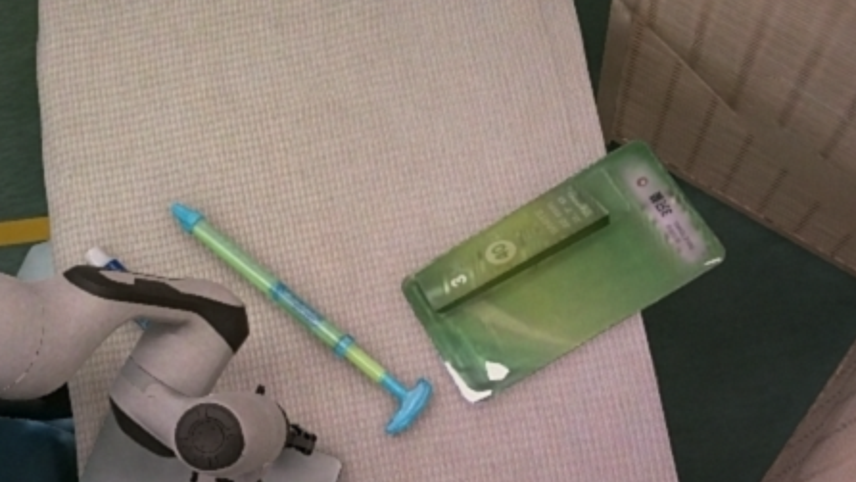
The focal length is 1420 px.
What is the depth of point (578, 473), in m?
1.713
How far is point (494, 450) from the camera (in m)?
1.735
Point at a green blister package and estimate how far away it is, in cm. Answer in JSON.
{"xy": [469, 298], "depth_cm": 178.2}
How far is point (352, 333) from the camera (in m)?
1.804
